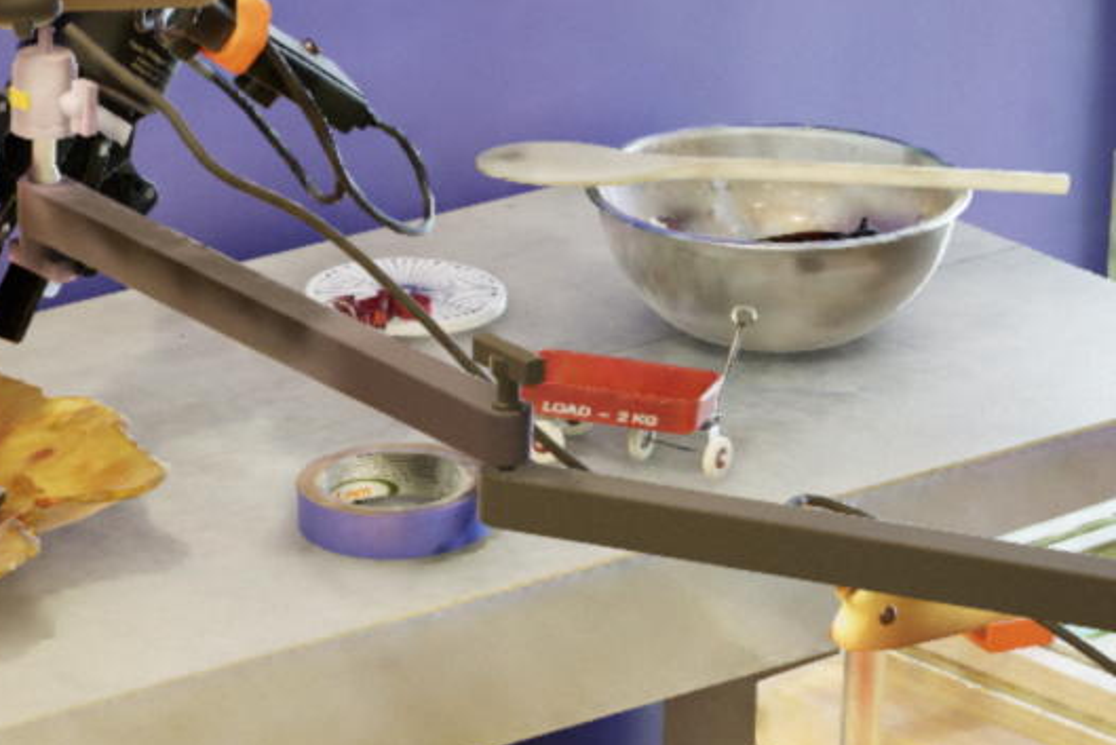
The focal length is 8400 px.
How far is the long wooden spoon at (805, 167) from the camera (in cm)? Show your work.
Real size ~ 26.0 cm
Edge pixels: (475, 163), (985, 170)
Size in pixels = sqrt((985 - 475)**2 + (170 - 163)**2) = 510 px
Distance = focal length * real size / size in pixels = 8400 * 26.0 / 510 = 428.2 cm
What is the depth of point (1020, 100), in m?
4.778
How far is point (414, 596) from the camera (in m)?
3.973
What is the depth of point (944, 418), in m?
4.196
